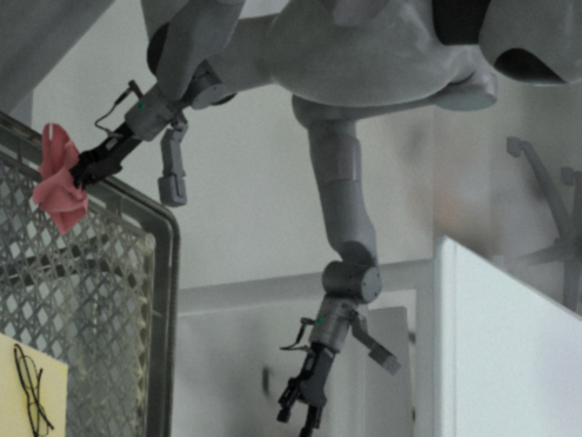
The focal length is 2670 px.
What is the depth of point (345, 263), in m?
4.402
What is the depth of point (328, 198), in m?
4.440
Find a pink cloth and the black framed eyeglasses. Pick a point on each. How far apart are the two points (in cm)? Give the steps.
Pink cloth: pixel (58, 206), depth ~ 403.9 cm
Black framed eyeglasses: pixel (40, 428), depth ~ 387.5 cm
Difference across the image ~ 32.6 cm
Depth difference = 403.9 - 387.5 = 16.4 cm
Straight-line distance = sqrt(difference across the image**2 + depth difference**2) = sqrt(32.6**2 + 16.4**2) = 36.5 cm
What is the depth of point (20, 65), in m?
4.495
